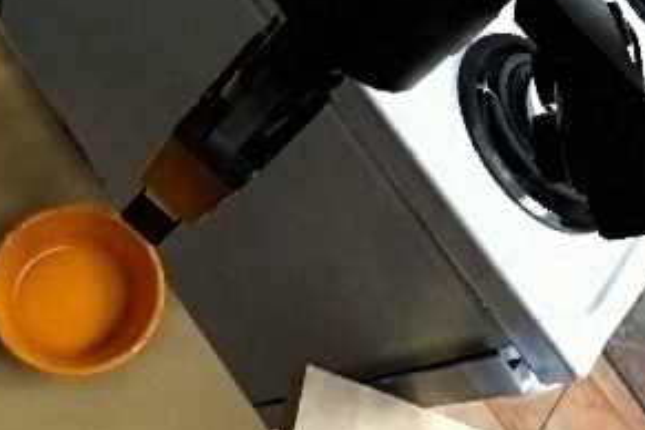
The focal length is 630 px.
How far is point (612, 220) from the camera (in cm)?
16.8
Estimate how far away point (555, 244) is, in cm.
49.3
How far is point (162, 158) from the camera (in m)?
0.20
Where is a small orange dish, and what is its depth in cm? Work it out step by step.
Pixel: (74, 267)
Edge pixels: (74, 203), (74, 376)
Size in the image = 376 − 203 = 173 px
True size ≈ 7.6 cm
Distance = focal length × true size ÷ size in the image = 630 × 7.6 ÷ 173 = 27.7 cm
